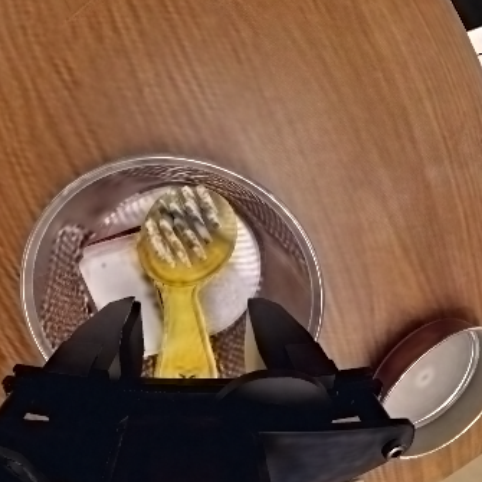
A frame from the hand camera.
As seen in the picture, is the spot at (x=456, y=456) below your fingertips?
yes
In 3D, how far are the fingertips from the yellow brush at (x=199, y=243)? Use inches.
1.5
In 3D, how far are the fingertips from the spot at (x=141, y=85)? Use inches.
4.4
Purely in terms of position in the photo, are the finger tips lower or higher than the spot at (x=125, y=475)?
higher
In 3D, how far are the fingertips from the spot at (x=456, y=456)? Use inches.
11.9
